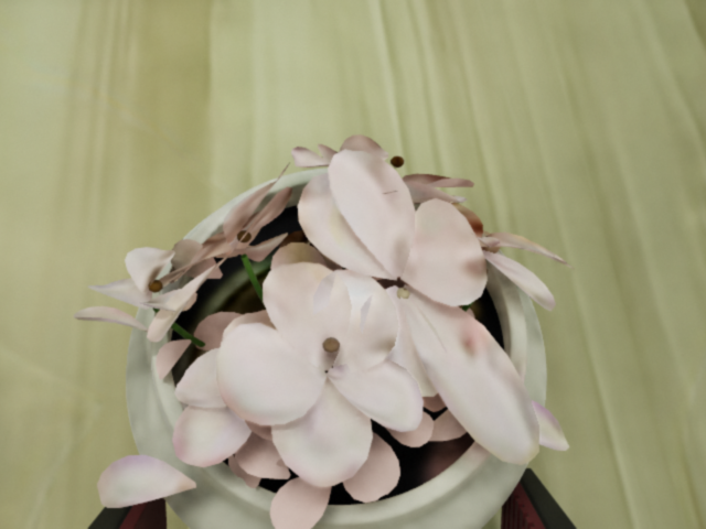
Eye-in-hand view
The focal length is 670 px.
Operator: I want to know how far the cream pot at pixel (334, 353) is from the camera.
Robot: 4.6 inches
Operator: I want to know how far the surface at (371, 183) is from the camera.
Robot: 5.1 inches
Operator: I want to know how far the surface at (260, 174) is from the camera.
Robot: 11.0 inches
